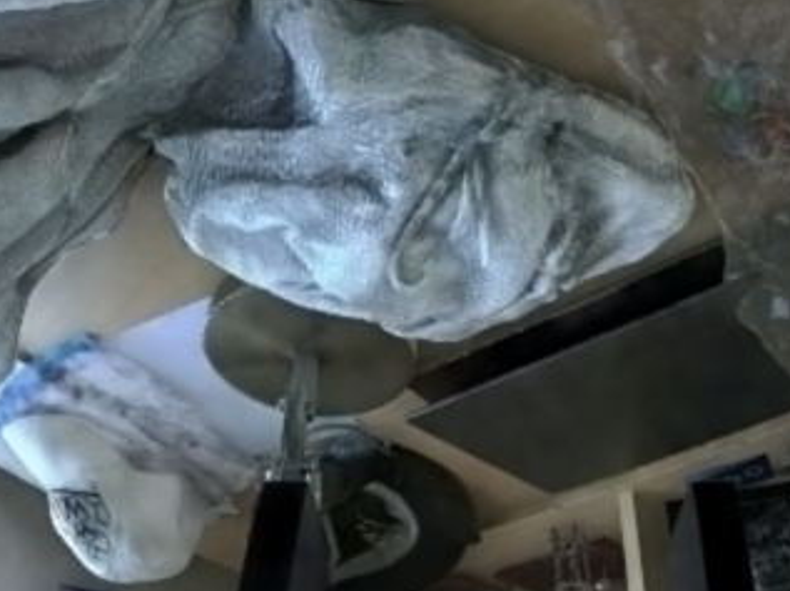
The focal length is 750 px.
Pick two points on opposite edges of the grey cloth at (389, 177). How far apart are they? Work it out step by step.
Physical span ≈ 19.0 cm
Endpoints: (279, 296), (506, 54)
Span in the image = √((506 − 279)² + (296 − 54)²) = 332 px
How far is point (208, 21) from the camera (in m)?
0.368
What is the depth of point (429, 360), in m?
0.625
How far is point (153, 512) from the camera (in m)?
0.707
